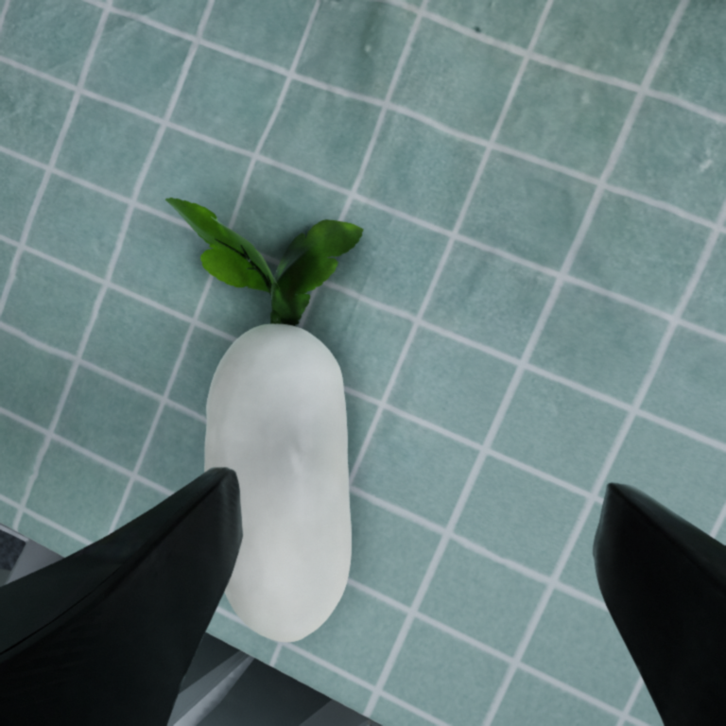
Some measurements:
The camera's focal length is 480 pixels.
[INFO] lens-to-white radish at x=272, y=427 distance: 167 mm
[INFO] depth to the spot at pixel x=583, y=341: 197 mm
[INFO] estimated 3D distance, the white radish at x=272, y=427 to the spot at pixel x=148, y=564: 88 mm
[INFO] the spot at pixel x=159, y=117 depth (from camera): 221 mm
